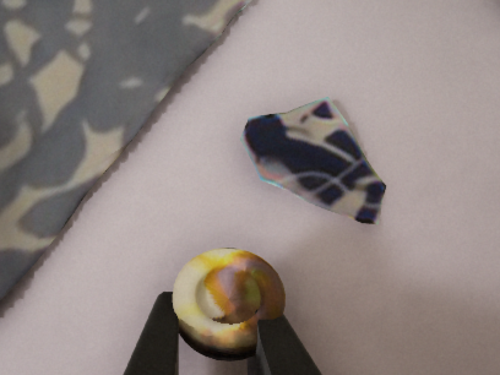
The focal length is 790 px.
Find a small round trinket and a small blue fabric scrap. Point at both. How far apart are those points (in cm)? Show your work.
Small round trinket: at (221, 280), depth ≈ 12.9 cm
Small blue fabric scrap: at (315, 156), depth ≈ 16.6 cm
Gap in the image plane ≈ 3.2 cm
Depth gap = 16.6 - 12.9 = 3.7 cm
Straight-line distance = sqrt(gap in the image plane^2 + depth gap^2) = sqrt(3.2^2 + 3.7^2) = 4.9 cm
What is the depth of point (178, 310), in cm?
12.5
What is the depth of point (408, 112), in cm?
17.2
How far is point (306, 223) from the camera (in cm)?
16.3
